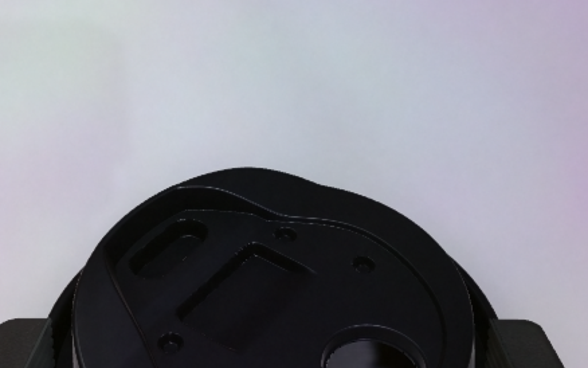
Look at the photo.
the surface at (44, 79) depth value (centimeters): 26.2
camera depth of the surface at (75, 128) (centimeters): 24.4
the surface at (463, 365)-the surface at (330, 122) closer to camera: surface at (463, 365)
